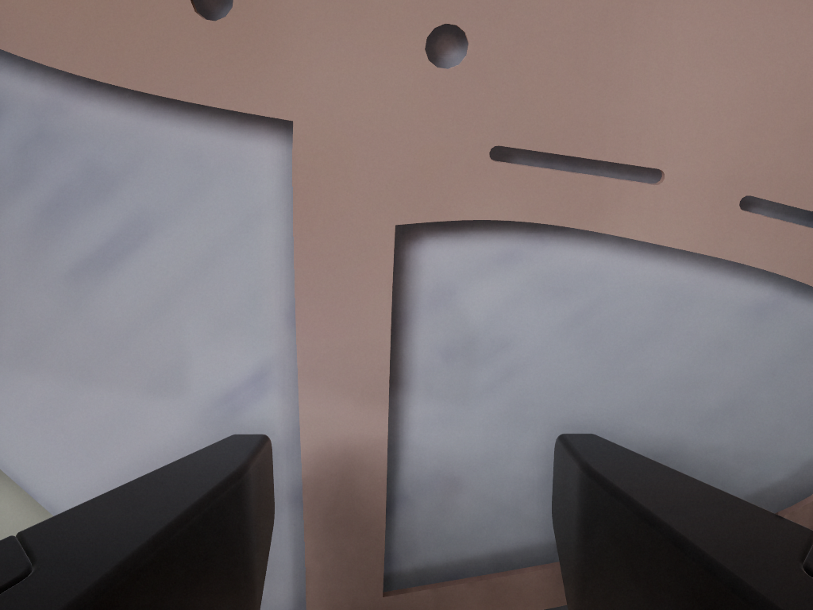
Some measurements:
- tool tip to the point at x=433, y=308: 2 centimetres
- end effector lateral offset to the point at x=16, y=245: left: 5 centimetres
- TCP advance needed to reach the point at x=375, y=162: 1 centimetre
